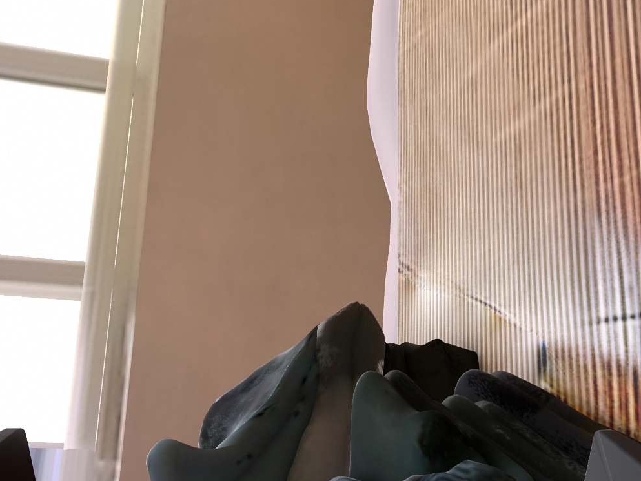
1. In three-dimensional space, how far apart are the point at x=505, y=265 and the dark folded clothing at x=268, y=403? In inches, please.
Going straight from the point at x=505, y=265 to the dark folded clothing at x=268, y=403 covers 8.5 in.
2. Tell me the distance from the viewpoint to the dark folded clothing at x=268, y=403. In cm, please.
The z-distance from the camera to the dark folded clothing at x=268, y=403 is 54.4 cm.
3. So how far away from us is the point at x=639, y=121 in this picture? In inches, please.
From the viewpoint of this photo, the point at x=639, y=121 is 17.0 in away.
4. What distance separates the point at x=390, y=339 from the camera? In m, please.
From the lens, the point at x=390, y=339 is about 0.787 m away.
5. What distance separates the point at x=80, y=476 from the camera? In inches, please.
Looking through the camera, the point at x=80, y=476 is about 42.8 in away.
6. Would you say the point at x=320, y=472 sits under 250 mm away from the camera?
nope
